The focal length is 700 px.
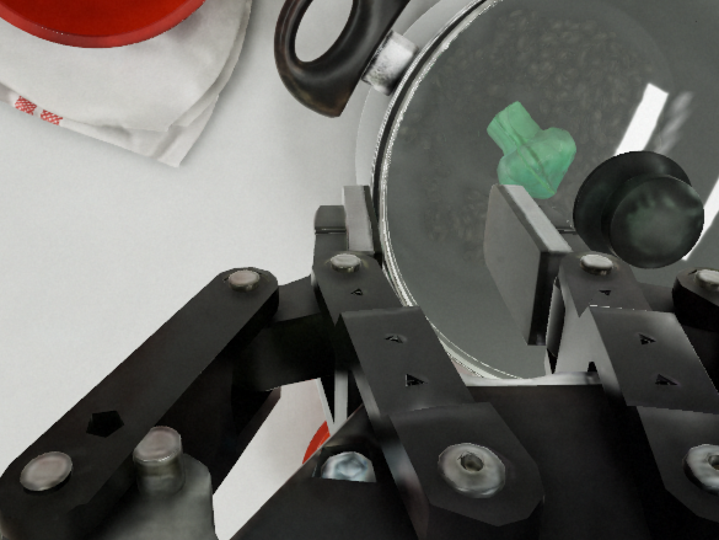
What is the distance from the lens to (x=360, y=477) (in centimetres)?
8.7

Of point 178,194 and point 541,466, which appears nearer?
point 541,466

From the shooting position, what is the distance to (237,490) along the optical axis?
1.826ft

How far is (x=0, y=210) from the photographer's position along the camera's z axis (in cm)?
44.5

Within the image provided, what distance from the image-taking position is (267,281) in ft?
0.398

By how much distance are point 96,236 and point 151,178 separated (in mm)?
56

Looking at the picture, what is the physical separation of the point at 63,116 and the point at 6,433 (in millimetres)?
252

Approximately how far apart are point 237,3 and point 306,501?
37.6 centimetres

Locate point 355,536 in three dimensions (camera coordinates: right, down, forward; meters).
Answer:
(-0.001, 0.028, 0.079)

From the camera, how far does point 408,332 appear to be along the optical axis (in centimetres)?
10.0

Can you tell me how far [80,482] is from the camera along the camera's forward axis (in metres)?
0.080

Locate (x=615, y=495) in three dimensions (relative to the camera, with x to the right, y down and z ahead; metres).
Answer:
(0.029, 0.025, 0.086)

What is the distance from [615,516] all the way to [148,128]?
0.387m

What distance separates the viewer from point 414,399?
0.088m

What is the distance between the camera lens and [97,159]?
0.440 m

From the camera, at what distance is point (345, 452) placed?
9.2cm

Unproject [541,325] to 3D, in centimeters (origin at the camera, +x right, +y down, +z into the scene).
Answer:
(3.6, 1.1, 14.5)
